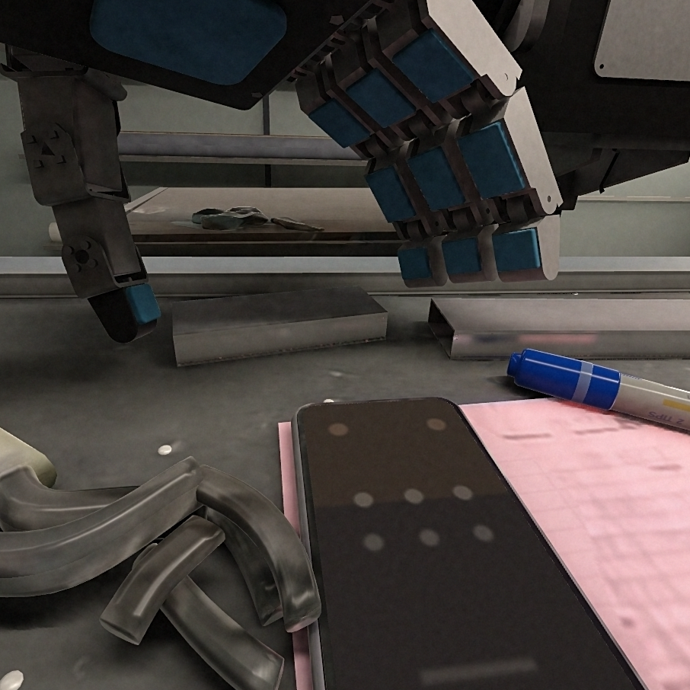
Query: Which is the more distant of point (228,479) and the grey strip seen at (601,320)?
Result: The grey strip seen at (601,320)
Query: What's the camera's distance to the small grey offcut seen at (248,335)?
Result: Around 23.7 centimeters
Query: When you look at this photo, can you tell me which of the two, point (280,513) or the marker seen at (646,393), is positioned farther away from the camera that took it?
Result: The marker seen at (646,393)
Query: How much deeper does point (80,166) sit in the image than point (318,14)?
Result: Around 3.4 centimeters
